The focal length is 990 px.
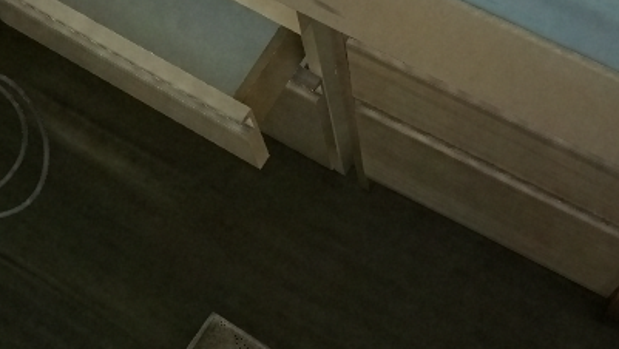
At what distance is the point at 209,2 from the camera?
1152 millimetres

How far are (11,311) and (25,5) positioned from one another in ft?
1.87

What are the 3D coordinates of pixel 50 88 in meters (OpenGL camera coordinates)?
(-0.419, 0.138, -1.590)

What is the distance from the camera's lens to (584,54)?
530 millimetres

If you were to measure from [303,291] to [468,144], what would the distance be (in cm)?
46.0

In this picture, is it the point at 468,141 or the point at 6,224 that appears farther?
the point at 6,224

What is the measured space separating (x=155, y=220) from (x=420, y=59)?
0.93 m

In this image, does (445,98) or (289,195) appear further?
(289,195)

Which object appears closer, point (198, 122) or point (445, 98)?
point (445, 98)

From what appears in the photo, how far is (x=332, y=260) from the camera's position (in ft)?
4.80

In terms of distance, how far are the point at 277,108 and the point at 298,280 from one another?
29.1cm

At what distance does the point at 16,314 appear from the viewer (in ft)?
4.83

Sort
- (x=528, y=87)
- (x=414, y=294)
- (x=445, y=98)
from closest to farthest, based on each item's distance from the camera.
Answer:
(x=528, y=87) < (x=445, y=98) < (x=414, y=294)

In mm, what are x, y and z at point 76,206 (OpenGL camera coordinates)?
(-360, -49, -1522)

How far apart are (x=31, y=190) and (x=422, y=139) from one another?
0.68 meters

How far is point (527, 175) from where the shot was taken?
107.3 cm

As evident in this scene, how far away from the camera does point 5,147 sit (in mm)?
1563

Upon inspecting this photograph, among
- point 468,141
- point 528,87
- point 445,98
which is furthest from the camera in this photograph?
point 468,141

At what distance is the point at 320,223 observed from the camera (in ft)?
4.87

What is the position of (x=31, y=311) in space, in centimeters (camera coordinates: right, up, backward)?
(-41.7, -20.5, -147.4)

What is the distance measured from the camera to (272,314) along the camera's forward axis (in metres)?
1.44

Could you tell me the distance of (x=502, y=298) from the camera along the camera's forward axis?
1.43 m

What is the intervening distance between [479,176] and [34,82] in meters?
0.79
